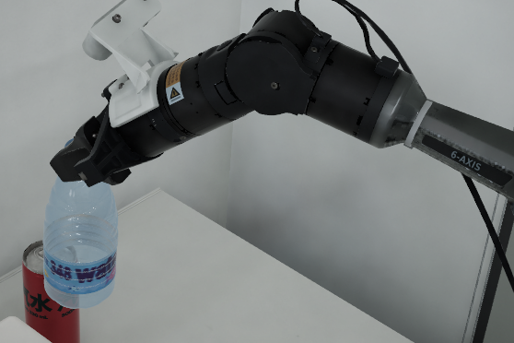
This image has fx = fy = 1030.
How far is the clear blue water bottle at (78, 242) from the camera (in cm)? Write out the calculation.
Real size: about 6.5 cm
Endpoints: (42, 240), (116, 245)
Size in the image = sqrt((116 - 42)^2 + (245 - 240)^2) = 74 px
Distance = focal length * real size / size in the image = 1030 * 6.5 / 74 = 90.5 cm
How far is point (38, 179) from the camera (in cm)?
122.3
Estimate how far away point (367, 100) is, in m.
0.70
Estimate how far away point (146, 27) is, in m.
1.26
